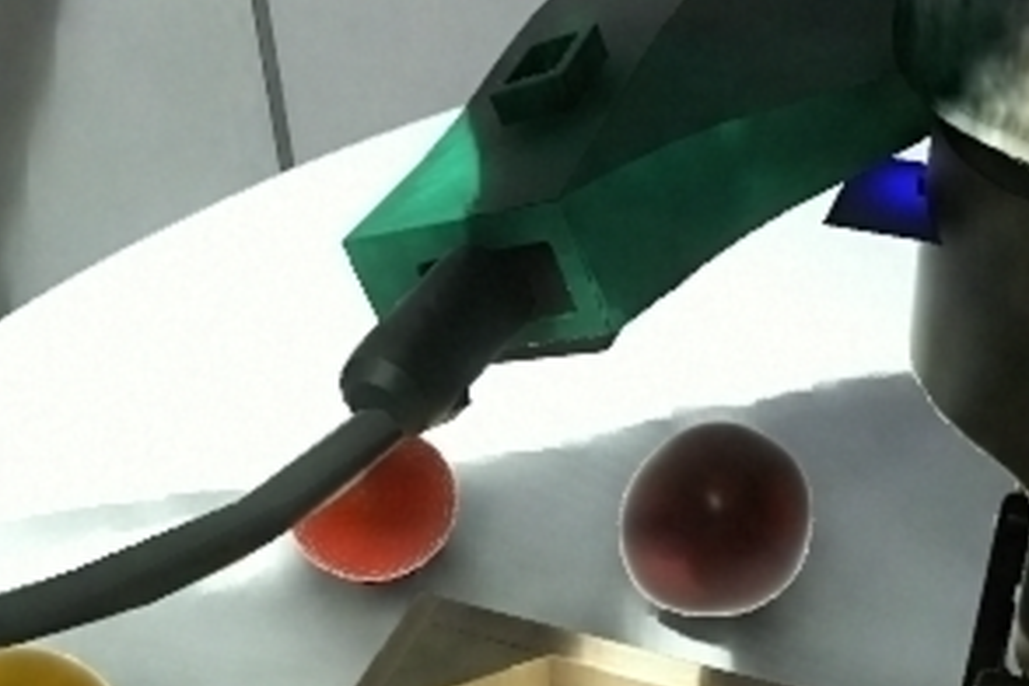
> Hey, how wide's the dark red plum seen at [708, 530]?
1.9 inches
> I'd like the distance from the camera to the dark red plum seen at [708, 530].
16.3 inches
